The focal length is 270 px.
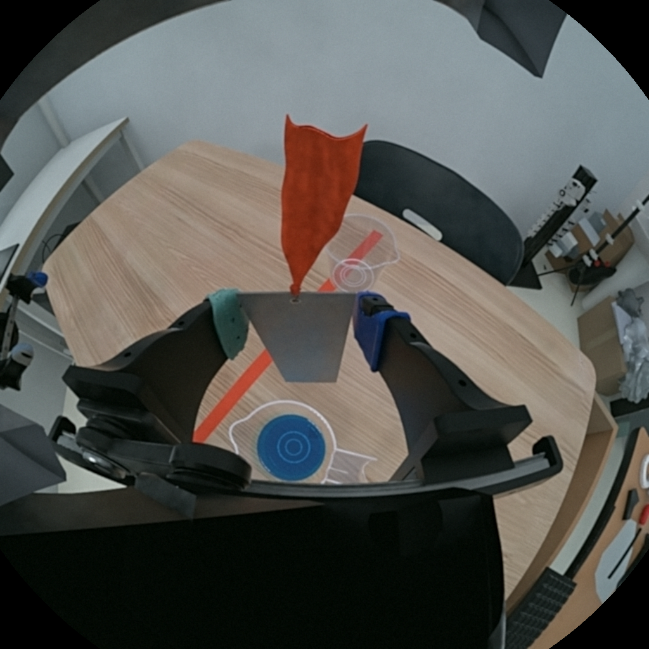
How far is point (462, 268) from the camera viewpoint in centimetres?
42.1

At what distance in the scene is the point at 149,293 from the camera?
1.285 feet

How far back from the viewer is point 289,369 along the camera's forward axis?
18.6 centimetres

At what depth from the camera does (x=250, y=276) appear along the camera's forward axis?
1.329 ft

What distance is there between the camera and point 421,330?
1.220ft

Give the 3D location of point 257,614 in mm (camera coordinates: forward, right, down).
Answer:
(10, -4, 19)

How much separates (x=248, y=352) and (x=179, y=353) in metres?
0.28

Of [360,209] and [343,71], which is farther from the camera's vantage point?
[343,71]

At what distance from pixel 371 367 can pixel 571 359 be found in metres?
0.50

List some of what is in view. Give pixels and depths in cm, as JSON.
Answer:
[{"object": "grey metal plate", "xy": [313, 334], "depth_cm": 12.7}, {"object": "orange tape", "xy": [219, 414], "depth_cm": 31.9}]

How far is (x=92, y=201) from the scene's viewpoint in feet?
3.57

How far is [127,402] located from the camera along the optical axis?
0.159 feet

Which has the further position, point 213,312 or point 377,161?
point 377,161

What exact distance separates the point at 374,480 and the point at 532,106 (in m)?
1.43

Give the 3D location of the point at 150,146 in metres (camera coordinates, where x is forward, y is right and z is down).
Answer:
(0.908, -0.825, -0.843)

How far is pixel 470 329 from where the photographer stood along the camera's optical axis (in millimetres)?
374

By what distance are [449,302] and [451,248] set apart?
7.94 inches

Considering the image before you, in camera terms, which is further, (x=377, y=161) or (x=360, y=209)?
(x=377, y=161)
